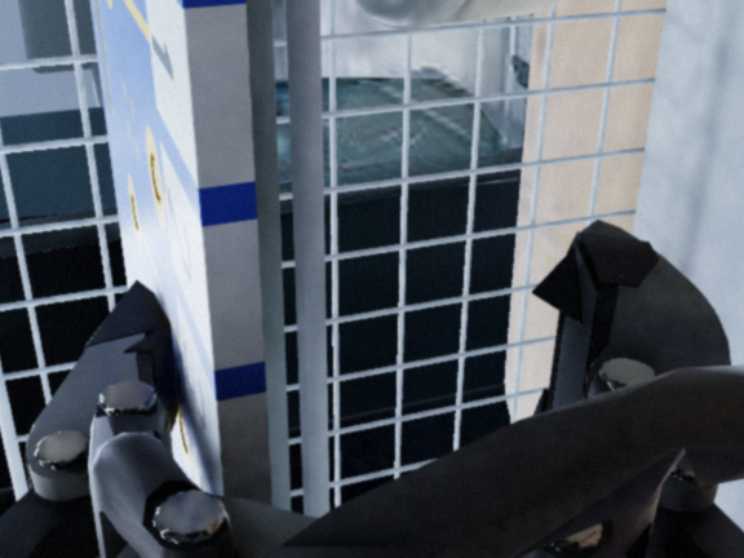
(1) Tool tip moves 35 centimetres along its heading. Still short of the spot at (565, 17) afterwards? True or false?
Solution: False.
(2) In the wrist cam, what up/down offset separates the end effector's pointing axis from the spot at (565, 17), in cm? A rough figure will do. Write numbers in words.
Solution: Three centimetres up.
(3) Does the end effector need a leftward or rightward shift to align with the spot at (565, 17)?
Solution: Right.
